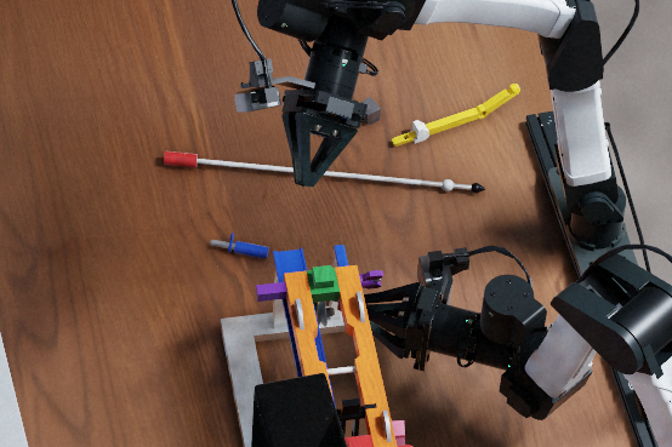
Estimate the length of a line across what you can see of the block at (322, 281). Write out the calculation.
True size ≈ 4.2 cm
Endpoints: (319, 266), (327, 301)
Size in the image = √((327 − 319)² + (301 − 266)²) = 36 px
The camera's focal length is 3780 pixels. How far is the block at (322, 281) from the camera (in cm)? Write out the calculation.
Depth = focal length × true size ÷ size in the image = 3780 × 4.2 ÷ 36 = 441.0 cm
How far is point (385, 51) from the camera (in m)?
4.752
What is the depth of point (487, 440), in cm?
442.2
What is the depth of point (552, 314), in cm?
453.3
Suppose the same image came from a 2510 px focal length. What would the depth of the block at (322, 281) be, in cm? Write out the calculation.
Depth = focal length × true size ÷ size in the image = 2510 × 4.2 ÷ 36 = 292.8 cm
